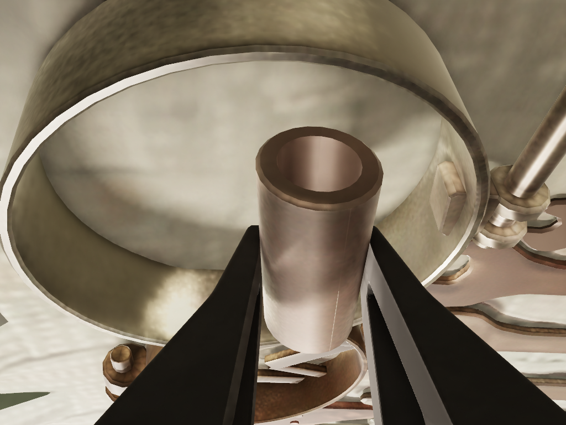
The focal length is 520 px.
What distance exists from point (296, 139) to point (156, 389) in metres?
0.060

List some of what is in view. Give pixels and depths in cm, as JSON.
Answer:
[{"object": "metal socket", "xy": [324, 178], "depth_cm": 12.4}]

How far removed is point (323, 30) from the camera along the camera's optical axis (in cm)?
10.3

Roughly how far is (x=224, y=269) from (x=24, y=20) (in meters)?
0.120

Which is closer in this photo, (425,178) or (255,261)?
(255,261)

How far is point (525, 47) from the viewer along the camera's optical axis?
145 millimetres

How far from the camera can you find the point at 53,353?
9.62 inches

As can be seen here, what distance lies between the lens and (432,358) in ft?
0.278

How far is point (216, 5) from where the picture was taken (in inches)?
4.14

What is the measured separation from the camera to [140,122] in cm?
14.6

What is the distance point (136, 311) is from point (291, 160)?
0.317 ft

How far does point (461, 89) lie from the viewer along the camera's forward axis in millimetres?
156

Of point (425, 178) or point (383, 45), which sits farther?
point (425, 178)

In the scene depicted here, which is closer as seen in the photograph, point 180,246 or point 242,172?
point 242,172

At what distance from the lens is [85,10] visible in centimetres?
12.2

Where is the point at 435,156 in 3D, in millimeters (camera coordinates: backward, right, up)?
(-172, 51, 18)

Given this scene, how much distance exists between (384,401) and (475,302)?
136 millimetres

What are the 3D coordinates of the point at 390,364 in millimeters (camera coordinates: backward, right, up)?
(-122, 25, -36)
